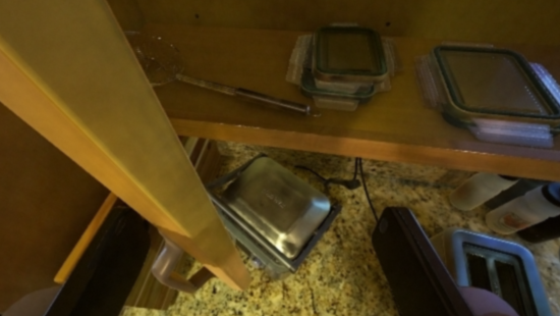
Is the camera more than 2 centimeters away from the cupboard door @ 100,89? yes
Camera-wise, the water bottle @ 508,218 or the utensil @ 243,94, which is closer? I'd say the utensil.
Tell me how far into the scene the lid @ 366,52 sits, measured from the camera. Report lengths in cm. It's roughly 40.1 centimeters from the lens.
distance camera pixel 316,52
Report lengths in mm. About 396 millimeters.
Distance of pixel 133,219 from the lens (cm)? Somewhere near 7.7 centimeters.
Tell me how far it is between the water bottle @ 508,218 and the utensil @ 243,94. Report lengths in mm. Around 848 millimeters, point to point.
